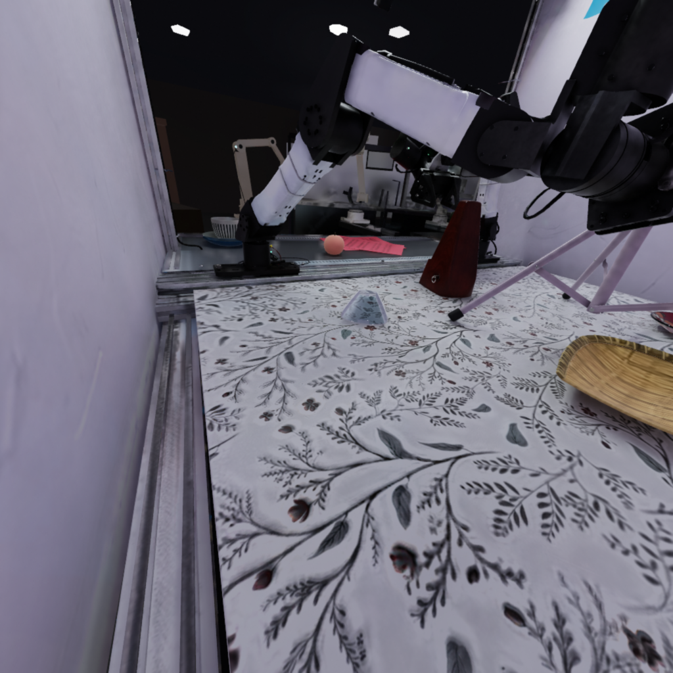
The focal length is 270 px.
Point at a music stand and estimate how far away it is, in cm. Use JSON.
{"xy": [627, 248], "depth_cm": 41.4}
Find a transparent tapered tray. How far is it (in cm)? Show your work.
Pixel: (361, 307)
Edges: (345, 305), (385, 309)
Size in the image = sqrt((385 - 345)^2 + (309 - 305)^2) = 40 px
True size ≈ 7.1 cm
Distance from the camera = focal length * true size / size in the image = 270 * 7.1 / 40 = 47.9 cm
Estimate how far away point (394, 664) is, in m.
0.13
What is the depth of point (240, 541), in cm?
16.9
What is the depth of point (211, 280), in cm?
59.1
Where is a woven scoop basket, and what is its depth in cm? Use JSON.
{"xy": [647, 374], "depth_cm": 36.4}
